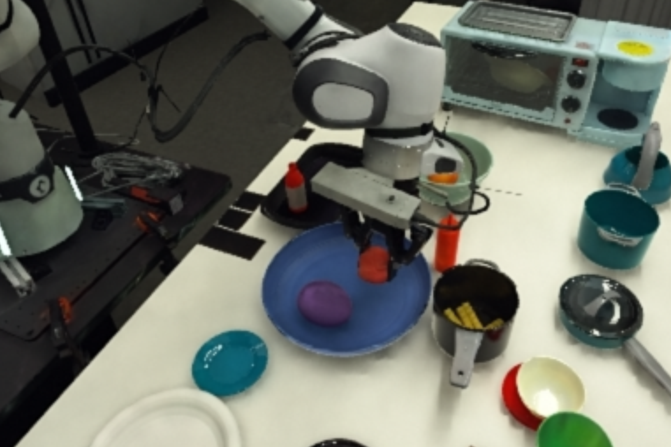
To grasp the small teal plate at [247, 359], what opening width is needed? In mm, please.
Answer:
~99 mm
If I'm looking through this camera, how far away is the light blue toaster oven at [488, 74]? In mm, please.
Answer:
~1156 mm
i need the depth for the small teal plate at [247, 359]
In mm, please.
Answer:
~735 mm
